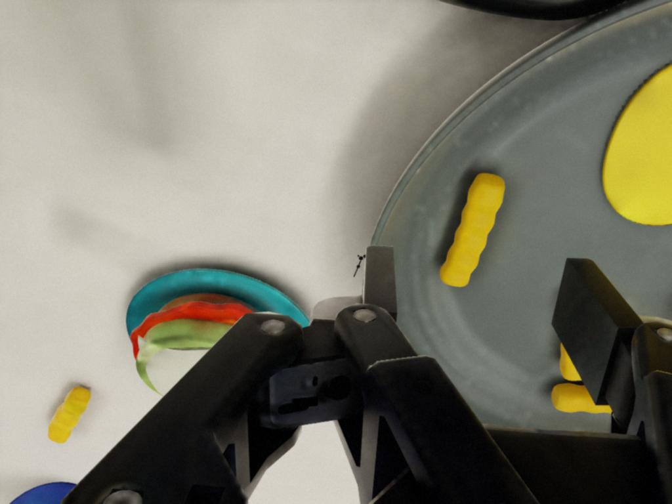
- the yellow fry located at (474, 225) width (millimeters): 12
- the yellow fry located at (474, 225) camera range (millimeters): 239
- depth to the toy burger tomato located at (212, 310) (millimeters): 277
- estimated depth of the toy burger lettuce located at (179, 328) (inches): 11
